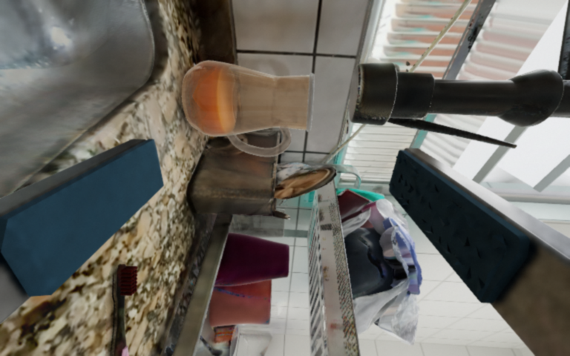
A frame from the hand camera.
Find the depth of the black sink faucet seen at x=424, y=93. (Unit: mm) approximately 180 mm
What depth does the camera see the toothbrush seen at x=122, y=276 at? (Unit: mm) approximately 206 mm
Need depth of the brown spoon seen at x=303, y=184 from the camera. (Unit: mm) approximately 332 mm
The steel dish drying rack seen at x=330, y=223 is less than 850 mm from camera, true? yes
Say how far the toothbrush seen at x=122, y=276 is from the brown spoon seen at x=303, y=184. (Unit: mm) approximately 225 mm
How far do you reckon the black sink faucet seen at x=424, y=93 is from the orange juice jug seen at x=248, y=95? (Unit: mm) approximately 202 mm
